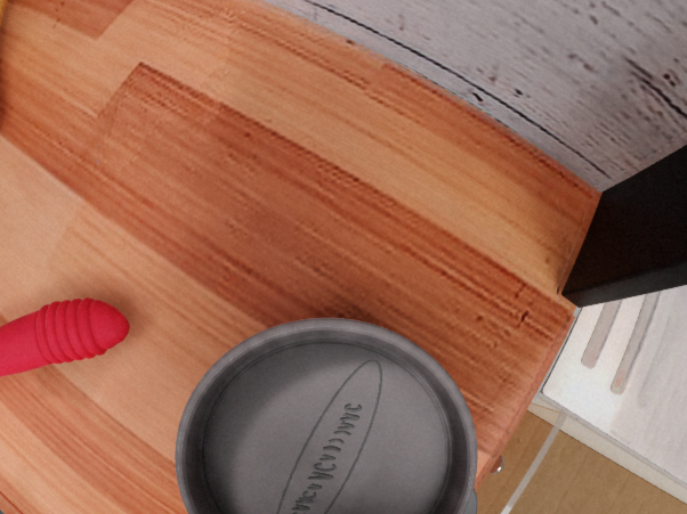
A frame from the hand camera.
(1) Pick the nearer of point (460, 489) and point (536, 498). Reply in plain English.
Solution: Point (460, 489), by the look of it.
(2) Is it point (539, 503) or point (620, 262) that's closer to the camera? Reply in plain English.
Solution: The nearer one is point (620, 262).
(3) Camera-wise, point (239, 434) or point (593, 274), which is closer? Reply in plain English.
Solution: Pretty sure it's point (239, 434).
